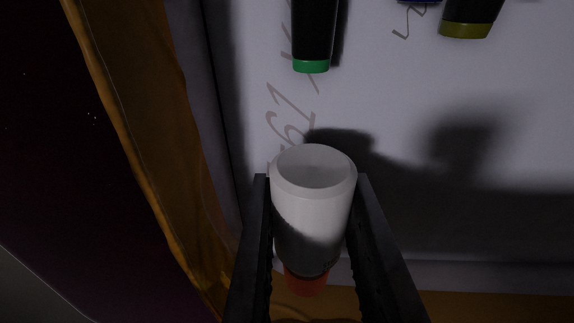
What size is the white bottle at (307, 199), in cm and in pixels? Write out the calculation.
Actual span ~ 4.8 cm
Edges: (292, 271), (319, 144)
Apparent span = sqrt((319 - 292)**2 + (271 - 144)**2) = 130 px
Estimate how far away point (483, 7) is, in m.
0.06
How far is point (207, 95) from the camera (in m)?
0.09
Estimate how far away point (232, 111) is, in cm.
9.8
